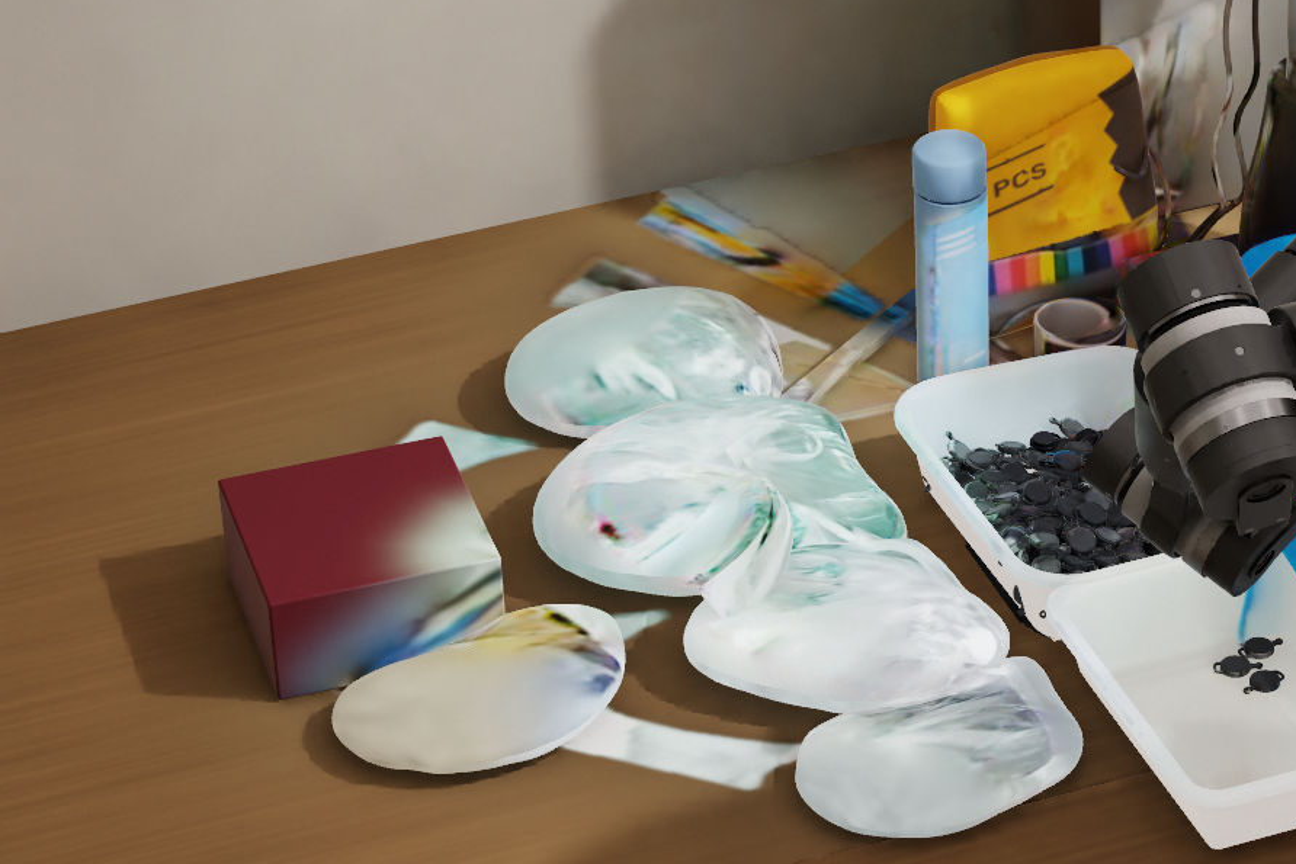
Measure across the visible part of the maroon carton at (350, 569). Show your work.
Physical size ≈ 23.4 cm
Endpoints: (236, 592), (492, 541)
Apparent size = √((492 − 236)² + (592 − 541)²) = 261 px
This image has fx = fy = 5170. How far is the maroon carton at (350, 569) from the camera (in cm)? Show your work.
Depth = focal length × physical size ÷ apparent size = 5170 × 23.4 ÷ 261 = 463.5 cm
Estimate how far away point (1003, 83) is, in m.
4.71
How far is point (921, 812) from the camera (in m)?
4.16
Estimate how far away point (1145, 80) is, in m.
4.88
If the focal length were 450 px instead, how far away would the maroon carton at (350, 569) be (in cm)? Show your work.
Depth = focal length × physical size ÷ apparent size = 450 × 23.4 ÷ 261 = 40.3 cm
